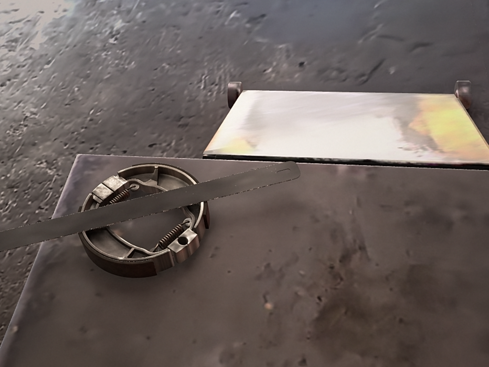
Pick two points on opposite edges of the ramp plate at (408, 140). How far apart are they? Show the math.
Physical size ≈ 29.4 cm
Edge pixels: (226, 115), (475, 123)
Size in pixels = √((475 - 226)² + (123 - 115)²) = 249 px
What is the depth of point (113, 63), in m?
1.104
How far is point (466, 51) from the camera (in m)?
1.056
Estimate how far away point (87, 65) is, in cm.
110.4
